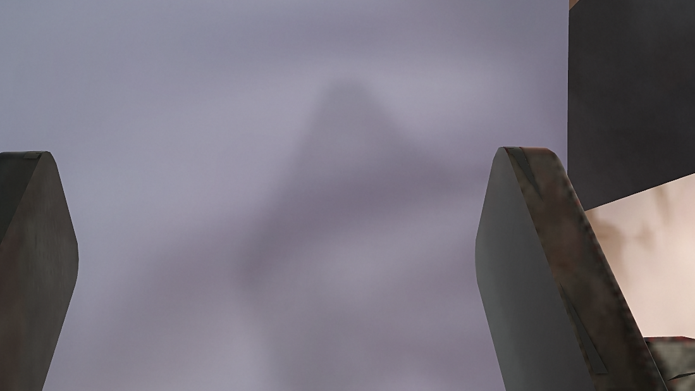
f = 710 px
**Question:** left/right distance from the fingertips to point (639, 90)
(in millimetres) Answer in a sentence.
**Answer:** The left/right gap between the gripper fingers and point (639, 90) measures 217 mm right.

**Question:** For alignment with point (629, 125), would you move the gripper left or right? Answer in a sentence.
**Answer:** From the hand's current position, point (629, 125) is to the right.

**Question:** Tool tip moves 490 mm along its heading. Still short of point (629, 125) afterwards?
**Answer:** No.

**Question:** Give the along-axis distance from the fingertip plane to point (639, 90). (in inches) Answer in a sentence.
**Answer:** The forward offset of point (639, 90) from the gripper's fingertips along the gripper's pointing direction is 12.0 in.

